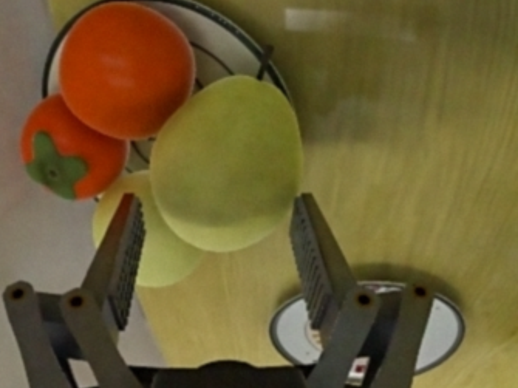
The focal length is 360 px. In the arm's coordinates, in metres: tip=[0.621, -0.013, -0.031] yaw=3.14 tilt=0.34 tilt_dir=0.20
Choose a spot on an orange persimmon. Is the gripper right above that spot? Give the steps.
Orange persimmon: at (115, 93)
Spot straight below the gripper: (251, 140)
Gap right in the picture ≈ -0.051 m
Gap up in the picture ≈ 0.046 m
Picture right, in the arm's axes = (cos(yaw), sin(yaw)) = (cos(3.14), sin(3.14)) = (-1.000, 0.002)
Picture up, in the arm's axes = (-sin(yaw), cos(yaw)) = (-0.002, -1.000)
Move = gap right · picture right + gap up · picture up = -0.051 · (-1.000, 0.002) + 0.046 · (-0.002, -1.000) = (0.051, -0.046) m
Goal = tip + move = (0.621, -0.013) + (0.051, -0.046) = (0.672, -0.059) m
Length of the move = √(0.051² + (-0.046)²) = 0.069 m
Lined up (within 0.02 m)? 0.069 ≥ 0.02, so no
